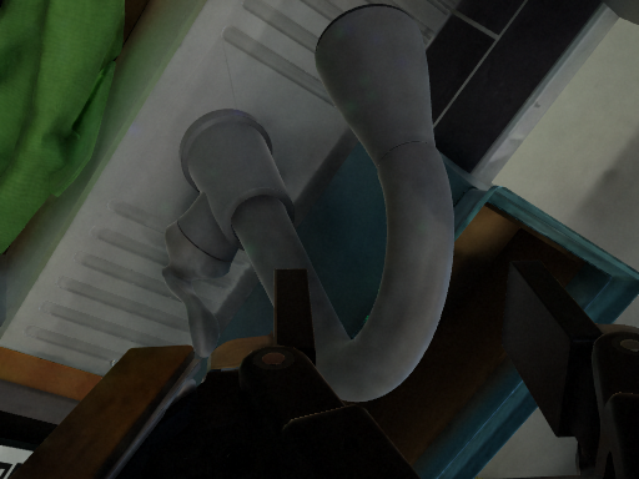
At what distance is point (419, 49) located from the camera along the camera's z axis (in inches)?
10.00

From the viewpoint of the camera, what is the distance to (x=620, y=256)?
1.43 meters

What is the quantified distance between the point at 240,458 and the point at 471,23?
1.052 ft

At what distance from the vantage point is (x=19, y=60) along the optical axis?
1.399 ft

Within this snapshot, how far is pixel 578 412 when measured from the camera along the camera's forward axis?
0.452 feet

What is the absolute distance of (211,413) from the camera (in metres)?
0.12

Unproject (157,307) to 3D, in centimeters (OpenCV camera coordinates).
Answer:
(-9.5, 4.0, 45.3)

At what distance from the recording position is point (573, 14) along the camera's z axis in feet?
1.11

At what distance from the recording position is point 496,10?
0.38 m

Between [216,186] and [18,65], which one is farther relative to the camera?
[18,65]

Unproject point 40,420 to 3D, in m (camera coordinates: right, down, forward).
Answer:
(-0.163, 0.106, 0.448)

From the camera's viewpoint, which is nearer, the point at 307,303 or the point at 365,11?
the point at 307,303

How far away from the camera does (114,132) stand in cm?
41.7

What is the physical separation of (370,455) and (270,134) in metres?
0.33

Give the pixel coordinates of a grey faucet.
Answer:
(388, 90)

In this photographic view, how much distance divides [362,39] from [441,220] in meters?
0.07

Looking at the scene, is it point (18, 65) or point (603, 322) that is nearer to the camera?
point (603, 322)

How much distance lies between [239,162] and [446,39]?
0.13 metres
